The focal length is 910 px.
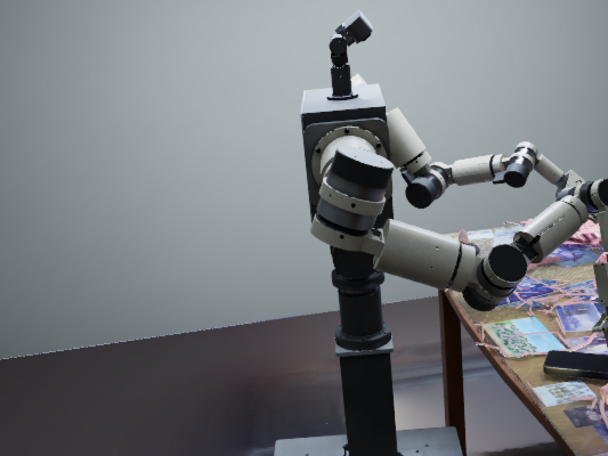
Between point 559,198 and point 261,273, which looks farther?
point 261,273

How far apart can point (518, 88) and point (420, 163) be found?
5.546 ft

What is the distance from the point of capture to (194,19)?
3637 mm

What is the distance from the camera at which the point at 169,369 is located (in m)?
3.694

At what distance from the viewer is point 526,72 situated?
12.752ft

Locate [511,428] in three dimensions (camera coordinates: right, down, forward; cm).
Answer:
(69.5, 67.0, 302.6)

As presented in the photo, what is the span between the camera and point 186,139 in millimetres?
3776

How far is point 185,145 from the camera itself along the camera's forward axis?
3.782 meters

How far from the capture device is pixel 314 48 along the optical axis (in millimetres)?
3734

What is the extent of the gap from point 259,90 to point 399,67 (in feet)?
1.960

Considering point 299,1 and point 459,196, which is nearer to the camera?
point 299,1

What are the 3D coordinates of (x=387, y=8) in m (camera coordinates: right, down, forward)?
(0.342, -0.902, 3.726)

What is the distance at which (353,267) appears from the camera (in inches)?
80.43

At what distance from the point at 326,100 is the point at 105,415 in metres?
1.879

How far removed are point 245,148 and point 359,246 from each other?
2.250 meters

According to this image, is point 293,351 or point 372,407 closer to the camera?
point 372,407

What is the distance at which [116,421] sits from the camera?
333.7 centimetres

